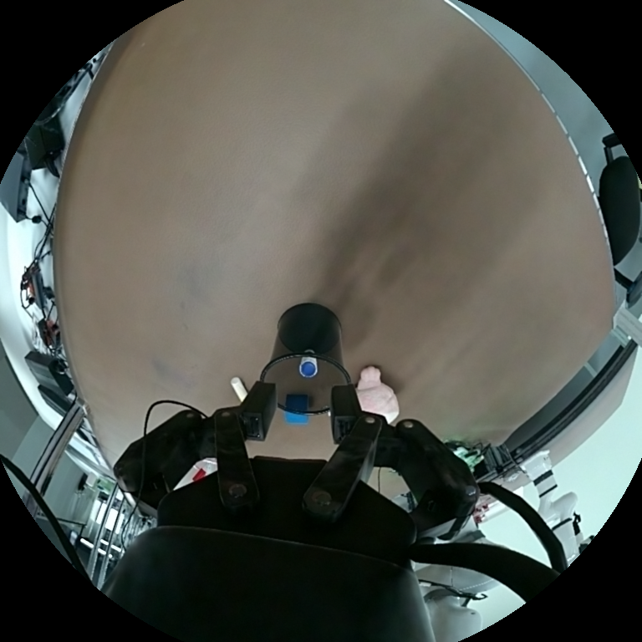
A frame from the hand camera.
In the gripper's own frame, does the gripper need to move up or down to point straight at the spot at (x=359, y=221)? To aim directly at the spot at (x=359, y=221), the end effector must shift, in its own frame, up.
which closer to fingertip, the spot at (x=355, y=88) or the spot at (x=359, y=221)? Looking at the spot at (x=355, y=88) and the spot at (x=359, y=221), the one closer to the robot's fingers is the spot at (x=359, y=221).
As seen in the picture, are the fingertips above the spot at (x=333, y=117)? No.
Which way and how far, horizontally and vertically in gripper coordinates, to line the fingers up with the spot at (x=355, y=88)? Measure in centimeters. The in-plane displacement from the gripper axis to the spot at (x=355, y=88) amounts to 4.6 centimetres right and 28.2 centimetres up.
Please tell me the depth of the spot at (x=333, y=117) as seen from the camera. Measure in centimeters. The spot at (x=333, y=117) appears at a camera distance of 17.5 centimetres.
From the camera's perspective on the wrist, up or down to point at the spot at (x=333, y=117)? In the gripper's camera frame, the direction toward the spot at (x=333, y=117) is up.
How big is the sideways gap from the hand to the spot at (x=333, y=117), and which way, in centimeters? To line the gripper up with the spot at (x=333, y=117), it needs to move 2.4 centimetres right.
